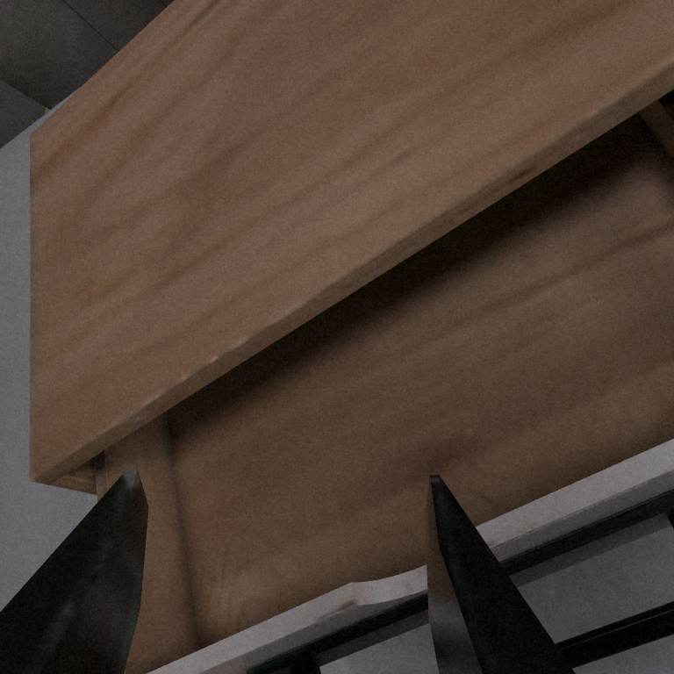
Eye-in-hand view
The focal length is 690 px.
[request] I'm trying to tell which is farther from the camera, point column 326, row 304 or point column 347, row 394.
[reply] point column 347, row 394
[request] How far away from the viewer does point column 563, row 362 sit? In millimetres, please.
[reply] 286 mm
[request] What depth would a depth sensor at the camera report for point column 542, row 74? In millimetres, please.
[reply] 248 mm
